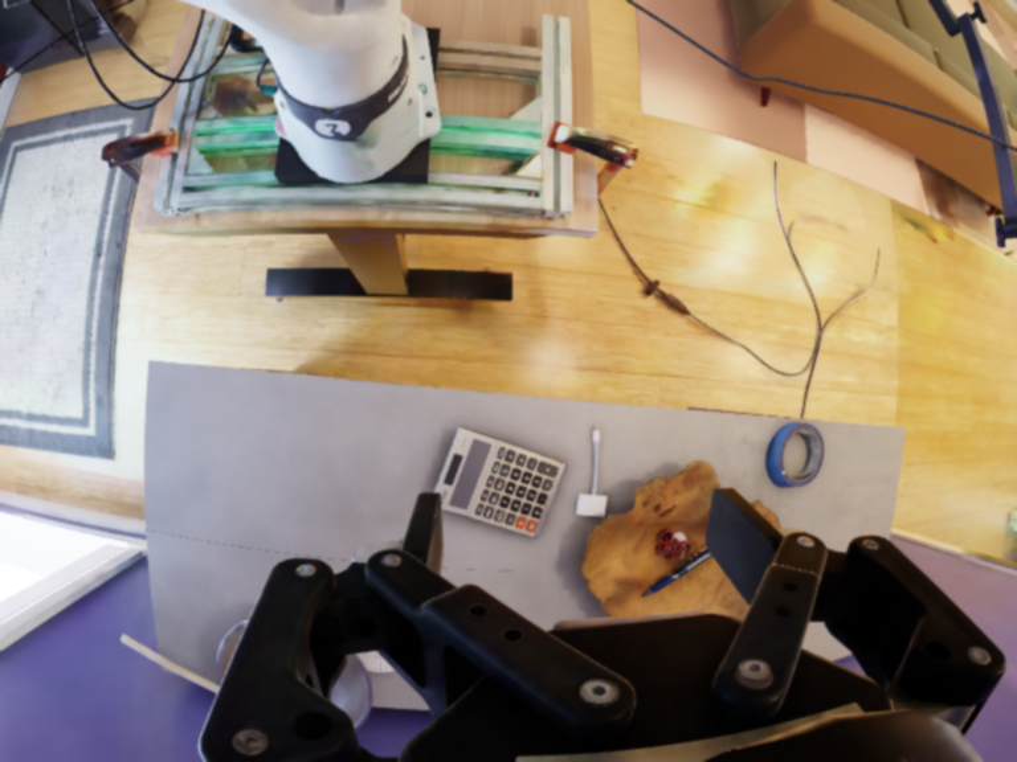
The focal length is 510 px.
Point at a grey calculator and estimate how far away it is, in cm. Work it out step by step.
Location: (507, 490)
Endpoints: (485, 522), (513, 444)
Size in the image = √((513 - 485)² + (522 - 444)²) = 83 px
True size ≈ 10.0 cm
Distance = focal length · true size / size in the image = 510 · 10.0 / 83 = 61.4 cm
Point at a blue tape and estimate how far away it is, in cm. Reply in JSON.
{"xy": [803, 478], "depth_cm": 66.8}
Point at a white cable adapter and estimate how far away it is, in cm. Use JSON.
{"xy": [592, 507], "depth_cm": 62.4}
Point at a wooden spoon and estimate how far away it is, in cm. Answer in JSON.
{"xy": [145, 650], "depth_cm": 45.8}
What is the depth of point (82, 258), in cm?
115.7
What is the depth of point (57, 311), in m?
1.142
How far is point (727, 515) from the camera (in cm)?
14.1
